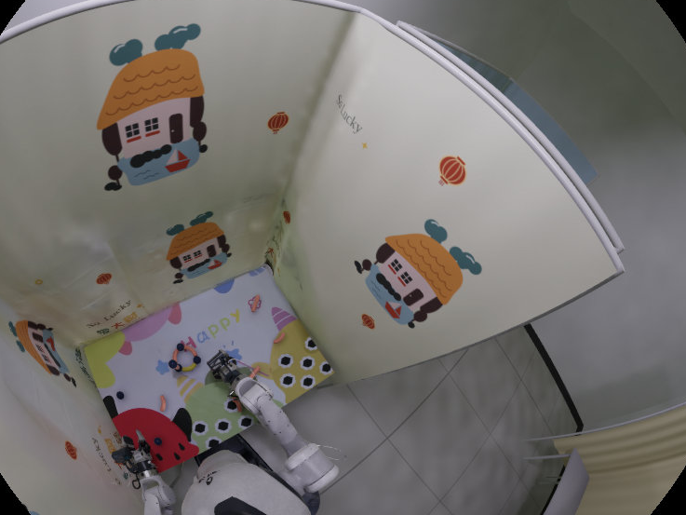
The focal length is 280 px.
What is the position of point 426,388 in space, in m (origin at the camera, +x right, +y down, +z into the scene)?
(0.674, 1.055, 2.006)

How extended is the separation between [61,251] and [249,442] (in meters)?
1.18

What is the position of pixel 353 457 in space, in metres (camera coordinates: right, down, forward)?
(0.072, 1.352, 1.549)

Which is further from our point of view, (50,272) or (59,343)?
(59,343)

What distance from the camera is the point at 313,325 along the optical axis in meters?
1.23

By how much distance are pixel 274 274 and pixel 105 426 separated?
1068mm

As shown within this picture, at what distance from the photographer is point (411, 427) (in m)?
1.79

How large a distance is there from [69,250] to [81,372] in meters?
0.70

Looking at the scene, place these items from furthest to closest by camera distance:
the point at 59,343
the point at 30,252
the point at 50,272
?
1. the point at 59,343
2. the point at 50,272
3. the point at 30,252

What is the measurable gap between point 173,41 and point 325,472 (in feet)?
3.25

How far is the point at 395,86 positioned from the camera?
489 millimetres

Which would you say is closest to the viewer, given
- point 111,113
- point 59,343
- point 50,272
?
point 111,113

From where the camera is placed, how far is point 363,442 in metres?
1.63

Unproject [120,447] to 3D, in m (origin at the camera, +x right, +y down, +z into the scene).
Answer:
(-0.898, 0.775, 0.684)

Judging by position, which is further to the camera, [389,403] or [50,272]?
[389,403]

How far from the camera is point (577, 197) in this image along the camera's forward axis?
1.130 feet

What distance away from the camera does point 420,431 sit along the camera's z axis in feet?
5.90

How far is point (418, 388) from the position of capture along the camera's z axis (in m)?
1.98

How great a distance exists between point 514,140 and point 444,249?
0.916 ft

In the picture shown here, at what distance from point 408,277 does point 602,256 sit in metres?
0.46

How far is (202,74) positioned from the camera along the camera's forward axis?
1.310 ft

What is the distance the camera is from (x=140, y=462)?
1.841 ft

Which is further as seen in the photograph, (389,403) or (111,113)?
(389,403)
